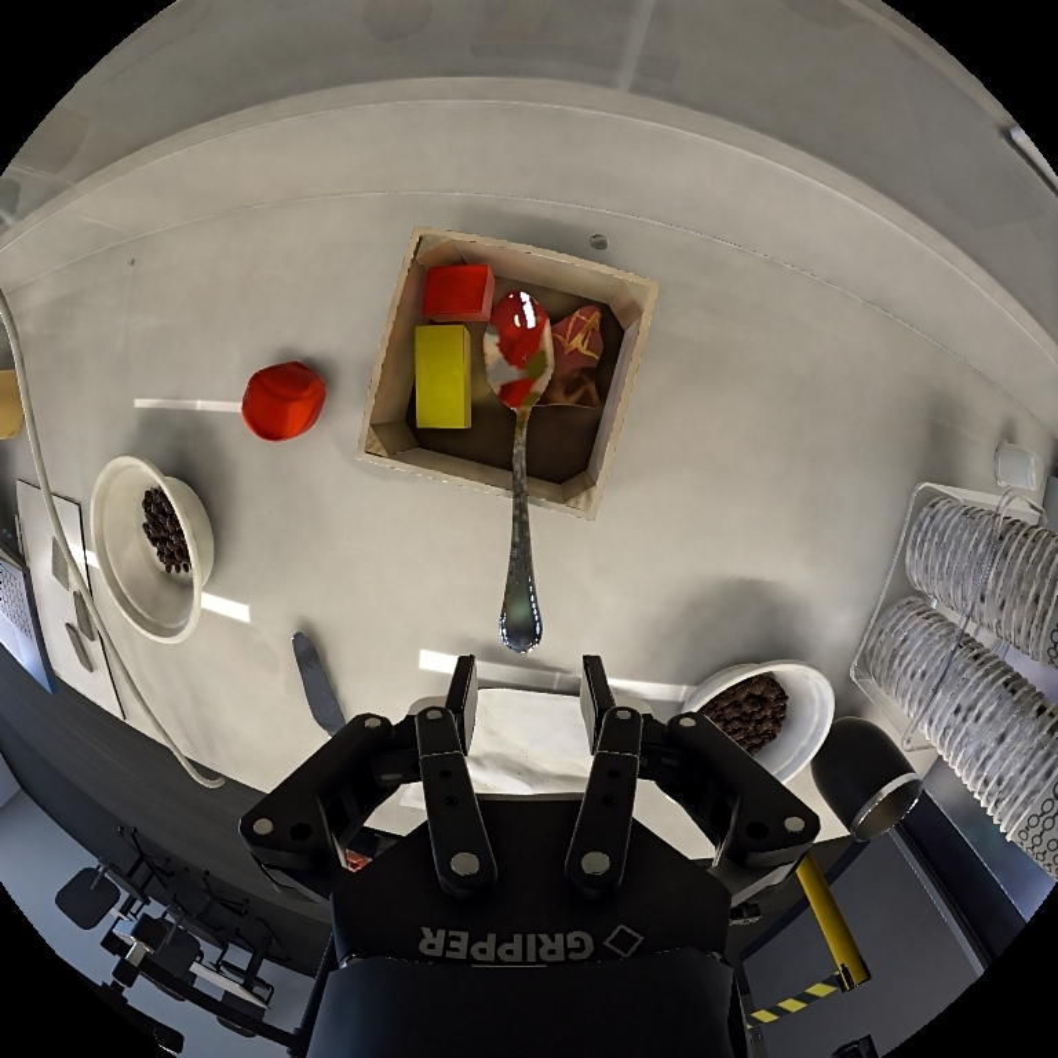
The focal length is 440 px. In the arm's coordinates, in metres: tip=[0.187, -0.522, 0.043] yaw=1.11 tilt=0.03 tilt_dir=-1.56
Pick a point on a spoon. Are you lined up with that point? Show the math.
Spoon: at (511, 343)
Going straight down, the gripper lands at: (531, 641)
Offset right in the image ≈ -0.013 m
Offset up in the image ≈ 0.145 m
Image right, in the arm's axes = (cos(yaw), sin(yaw)) = (cos(1.11), sin(1.11)) = (0.445, 0.896)
Image up, in the arm's axes = (-sin(yaw), cos(yaw)) = (-0.896, 0.445)
Move = offset right · image right + offset up · image up = -0.013 · (0.445, 0.896) + 0.145 · (-0.896, 0.445) = (-0.136, 0.053) m
Goal = tip + move = (0.187, -0.522) + (-0.136, 0.053) = (0.051, -0.469) m
Distance to move = √((-0.136)² + 0.053²) = 0.146 m
Lined up (within 0.02 m)? 0.146 ≥ 0.02, so no
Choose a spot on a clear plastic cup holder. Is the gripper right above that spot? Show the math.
Clear plastic cup holder: at (918, 645)
Going straight down, the gripper lands at: (531, 641)
Offset right in the image ≈ 0.304 m
Offset up in the image ≈ -0.051 m
Image right, in the arm's axes = (cos(yaw), sin(yaw)) = (cos(1.11), sin(1.11)) = (0.445, 0.896)
Image up, in the arm's axes = (-sin(yaw), cos(yaw)) = (-0.896, 0.445)
Move = offset right · image right + offset up · image up = 0.304 · (0.445, 0.896) + (-0.051) · (-0.896, 0.445) = (0.181, 0.250) m
Goal = tip + move = (0.187, -0.522) + (0.181, 0.250) = (0.368, -0.272) m
Distance to move = √(0.181² + 0.250²) = 0.309 m
Lined up (within 0.02 m)? 0.309 ≥ 0.02, so no
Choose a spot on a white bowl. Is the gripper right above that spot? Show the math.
White bowl: at (159, 602)
Going straight down, the gripper lands at: (531, 641)
Offset right in the image ≈ -0.335 m
Offset up in the image ≈ -0.038 m (measured parallel to the ground, though from here the point appears above the landing spot)
Image right, in the arm's axes = (cos(yaw), sin(yaw)) = (cos(1.11), sin(1.11)) = (0.445, 0.896)
Image up, in the arm's axes = (-sin(yaw), cos(yaw)) = (-0.896, 0.445)
Move = offset right · image right + offset up · image up = -0.335 · (0.445, 0.896) + (-0.038) · (-0.896, 0.445) = (-0.115, -0.317) m
Goal = tip + move = (0.187, -0.522) + (-0.115, -0.317) = (0.072, -0.839) m
Distance to move = √((-0.115)² + (-0.317)²) = 0.337 m
Lined up (within 0.02 m)? 0.337 ≥ 0.02, so no
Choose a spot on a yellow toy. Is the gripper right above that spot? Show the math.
Yellow toy: at (437, 350)
Going straight down, the gripper lands at: (531, 641)
Offset right in the image ≈ -0.055 m
Offset up in the image ≈ 0.139 m
Image right, in the arm's axes = (cos(yaw), sin(yaw)) = (cos(1.11), sin(1.11)) = (0.445, 0.896)
Image up, in the arm's axes = (-sin(yaw), cos(yaw)) = (-0.896, 0.445)
Move = offset right · image right + offset up · image up = -0.055 · (0.445, 0.896) + 0.139 · (-0.896, 0.445) = (-0.149, 0.013) m
Goal = tip + move = (0.187, -0.522) + (-0.149, 0.013) = (0.038, -0.509) m
Distance to move = √((-0.149)² + 0.013²) = 0.150 m
Lined up (within 0.02 m)? 0.150 ≥ 0.02, so no
